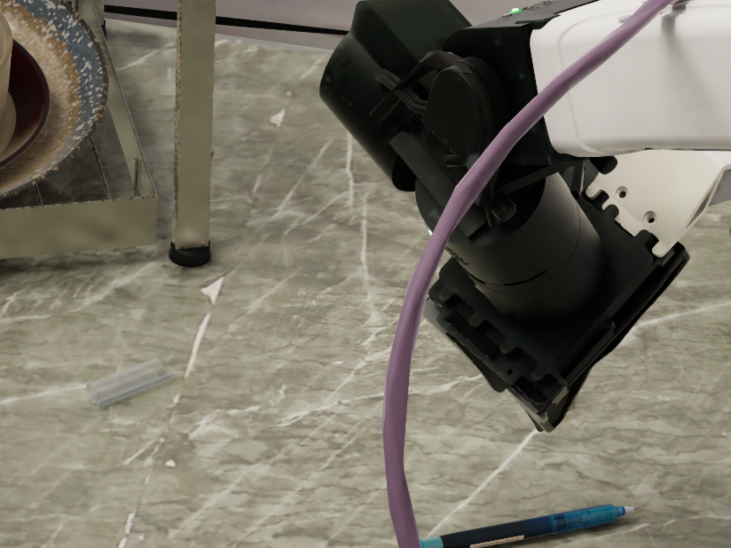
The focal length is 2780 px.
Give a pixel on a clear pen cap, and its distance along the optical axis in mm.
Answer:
(102, 387), 1474 mm

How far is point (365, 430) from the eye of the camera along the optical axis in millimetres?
1476

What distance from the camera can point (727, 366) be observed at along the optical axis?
5.076 ft

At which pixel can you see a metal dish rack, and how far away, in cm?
(188,106), 154.1 cm

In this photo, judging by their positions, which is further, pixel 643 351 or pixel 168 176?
pixel 168 176

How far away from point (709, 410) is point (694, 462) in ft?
0.162

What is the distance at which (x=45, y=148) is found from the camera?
63.78 inches

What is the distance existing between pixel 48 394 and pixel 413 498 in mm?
208

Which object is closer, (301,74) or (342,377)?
(342,377)

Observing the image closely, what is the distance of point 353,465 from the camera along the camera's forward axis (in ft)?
4.756

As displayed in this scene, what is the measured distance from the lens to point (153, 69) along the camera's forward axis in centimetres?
177.8

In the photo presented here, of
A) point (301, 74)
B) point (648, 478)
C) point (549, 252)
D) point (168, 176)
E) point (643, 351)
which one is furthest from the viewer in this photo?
point (301, 74)

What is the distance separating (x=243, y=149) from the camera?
170.4cm

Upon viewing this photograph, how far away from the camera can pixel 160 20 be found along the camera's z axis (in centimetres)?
187.9

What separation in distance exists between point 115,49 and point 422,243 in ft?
0.937

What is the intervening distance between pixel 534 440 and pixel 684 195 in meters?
0.277

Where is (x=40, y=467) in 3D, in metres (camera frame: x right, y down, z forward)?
(-0.167, 0.100, 1.431)

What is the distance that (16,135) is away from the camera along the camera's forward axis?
1608 millimetres

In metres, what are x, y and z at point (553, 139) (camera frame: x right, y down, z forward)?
(0.073, -0.052, 1.083)

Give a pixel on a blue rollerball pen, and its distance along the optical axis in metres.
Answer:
[562, 524], 1.408 metres
